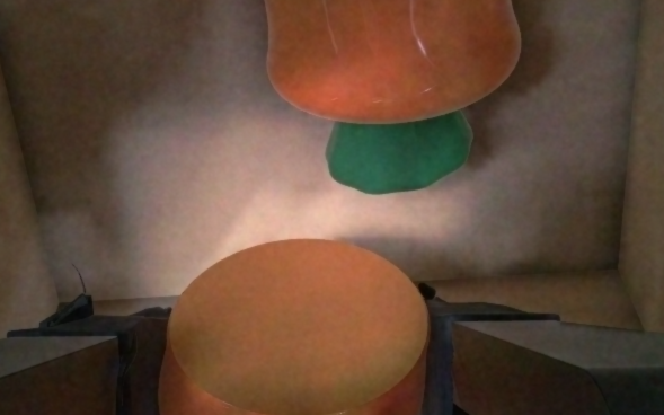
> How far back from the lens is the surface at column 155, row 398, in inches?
About 5.1 in.
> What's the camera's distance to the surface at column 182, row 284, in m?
About 0.188 m.
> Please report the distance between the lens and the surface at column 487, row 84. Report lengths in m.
About 0.133 m.
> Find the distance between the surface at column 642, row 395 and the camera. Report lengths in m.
About 0.068 m.
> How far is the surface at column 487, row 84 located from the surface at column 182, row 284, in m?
About 0.078 m.
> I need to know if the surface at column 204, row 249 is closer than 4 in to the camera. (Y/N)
N.
